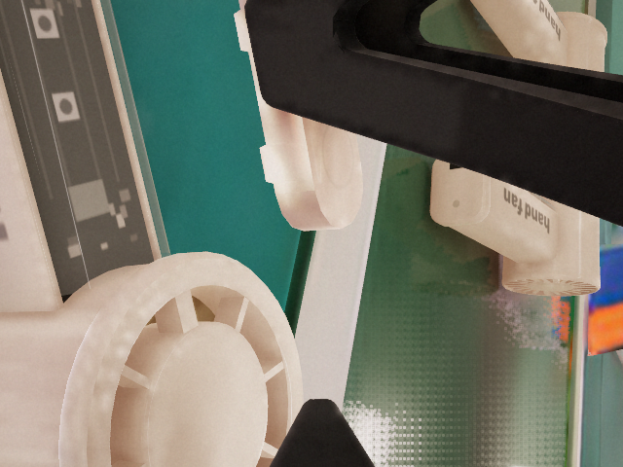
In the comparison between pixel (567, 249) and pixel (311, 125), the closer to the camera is pixel (311, 125).
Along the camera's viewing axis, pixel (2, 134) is 0.115 m out.
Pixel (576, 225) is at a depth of 0.417 m.
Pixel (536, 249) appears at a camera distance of 0.394 m.
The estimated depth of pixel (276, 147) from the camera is 0.102 m.
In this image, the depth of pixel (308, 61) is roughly 0.089 m.
